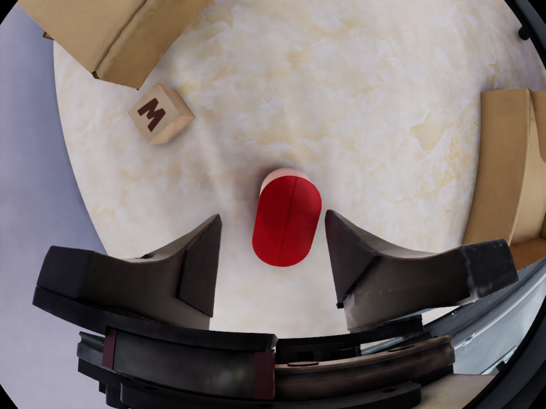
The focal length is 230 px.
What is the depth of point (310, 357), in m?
0.088
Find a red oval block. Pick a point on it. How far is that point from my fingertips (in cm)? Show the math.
Where the fingertips would meet: at (273, 210), depth ~ 14.5 cm
Red oval block: at (279, 211), depth ~ 13.9 cm
Ahead = object depth - fingertip depth = 13.9 - 14.5 = -0.6 cm
Right of the fingertips ~ 0.4 cm
Down from the fingertips ~ 0.1 cm
Straight-line distance = sqrt(ahead**2 + right**2 + down**2) = sqrt((-0.6)**2 + 0.4**2 + 0.1**2) = 0.7 cm
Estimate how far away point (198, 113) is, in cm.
15.1
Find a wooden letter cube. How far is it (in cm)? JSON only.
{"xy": [154, 110], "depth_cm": 12.1}
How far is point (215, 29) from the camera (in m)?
0.131
